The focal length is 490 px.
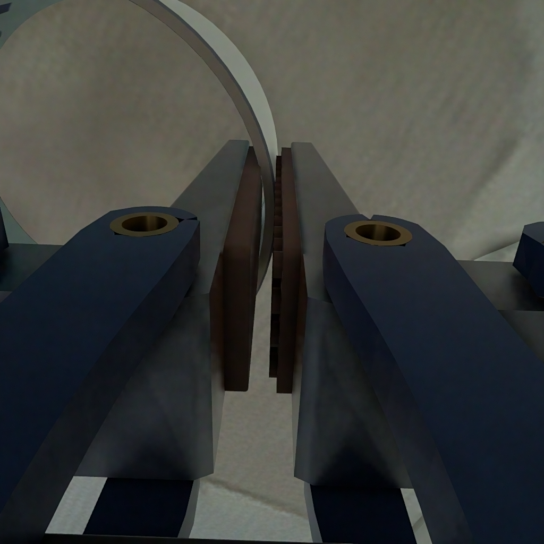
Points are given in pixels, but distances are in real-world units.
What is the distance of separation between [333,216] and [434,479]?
42mm

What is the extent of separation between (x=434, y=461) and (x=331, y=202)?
0.048 metres

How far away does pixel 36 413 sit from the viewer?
2.2 cm

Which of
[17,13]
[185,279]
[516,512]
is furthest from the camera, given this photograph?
[17,13]

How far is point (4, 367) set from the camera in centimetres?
2.5

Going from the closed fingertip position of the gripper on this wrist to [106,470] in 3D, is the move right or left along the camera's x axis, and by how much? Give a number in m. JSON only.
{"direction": "left", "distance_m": 0.016}

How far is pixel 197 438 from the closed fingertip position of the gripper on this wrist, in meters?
0.064

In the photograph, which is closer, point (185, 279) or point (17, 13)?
point (185, 279)

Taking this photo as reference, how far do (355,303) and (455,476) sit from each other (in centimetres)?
1.5

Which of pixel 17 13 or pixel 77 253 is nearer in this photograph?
pixel 77 253

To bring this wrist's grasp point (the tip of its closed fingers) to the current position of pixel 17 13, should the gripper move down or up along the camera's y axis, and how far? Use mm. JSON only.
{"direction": "up", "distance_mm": 41}

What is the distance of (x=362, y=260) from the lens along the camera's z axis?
3.8 cm

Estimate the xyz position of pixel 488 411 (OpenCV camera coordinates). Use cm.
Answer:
(1.0, 0.7, 2.3)

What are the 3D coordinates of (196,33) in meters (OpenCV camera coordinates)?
(-0.012, -0.038, 0.077)

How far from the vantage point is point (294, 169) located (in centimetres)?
8.2

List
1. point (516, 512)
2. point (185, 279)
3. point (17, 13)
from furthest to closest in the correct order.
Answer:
point (17, 13) > point (185, 279) > point (516, 512)

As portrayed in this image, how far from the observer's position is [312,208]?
63mm

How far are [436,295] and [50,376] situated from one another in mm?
24

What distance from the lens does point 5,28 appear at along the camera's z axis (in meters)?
0.111

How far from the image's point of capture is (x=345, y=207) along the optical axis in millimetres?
64

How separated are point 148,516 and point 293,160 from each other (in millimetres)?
61

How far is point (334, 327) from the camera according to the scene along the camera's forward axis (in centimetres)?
4.2

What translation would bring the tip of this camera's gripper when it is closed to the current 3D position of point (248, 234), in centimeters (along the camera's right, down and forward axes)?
(-0.2, 1.2, -4.6)

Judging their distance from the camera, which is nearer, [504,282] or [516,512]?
[516,512]

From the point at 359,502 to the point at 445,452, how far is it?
33mm

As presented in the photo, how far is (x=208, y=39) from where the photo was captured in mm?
82

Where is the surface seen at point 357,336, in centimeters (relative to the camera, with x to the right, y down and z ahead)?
(0.6, 0.4, 3.3)
